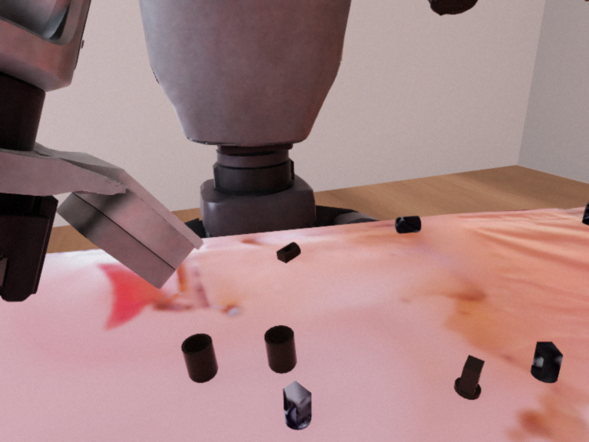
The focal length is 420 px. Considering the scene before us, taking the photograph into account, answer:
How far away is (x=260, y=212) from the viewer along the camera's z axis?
46.2cm

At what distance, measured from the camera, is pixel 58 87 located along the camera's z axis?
0.138 m

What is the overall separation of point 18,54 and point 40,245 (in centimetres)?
5.9

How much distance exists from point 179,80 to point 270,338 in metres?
0.273

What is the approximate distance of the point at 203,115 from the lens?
40.6cm

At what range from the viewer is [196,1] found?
349 millimetres

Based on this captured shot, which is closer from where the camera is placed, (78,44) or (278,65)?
(78,44)

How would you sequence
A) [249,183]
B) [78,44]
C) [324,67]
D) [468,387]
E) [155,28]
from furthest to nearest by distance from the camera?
[249,183] > [324,67] > [155,28] > [468,387] > [78,44]

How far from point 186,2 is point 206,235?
0.800 feet

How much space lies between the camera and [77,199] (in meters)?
0.165

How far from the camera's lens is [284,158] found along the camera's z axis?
0.477m

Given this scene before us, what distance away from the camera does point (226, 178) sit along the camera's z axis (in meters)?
0.471

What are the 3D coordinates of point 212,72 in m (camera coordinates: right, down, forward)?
(-0.075, -0.134, 0.383)

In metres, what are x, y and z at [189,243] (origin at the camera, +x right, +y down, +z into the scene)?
(-0.043, 0.009, 0.173)

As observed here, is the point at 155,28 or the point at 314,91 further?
the point at 314,91

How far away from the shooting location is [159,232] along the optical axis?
0.163 metres

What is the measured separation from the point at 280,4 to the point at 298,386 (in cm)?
31.3
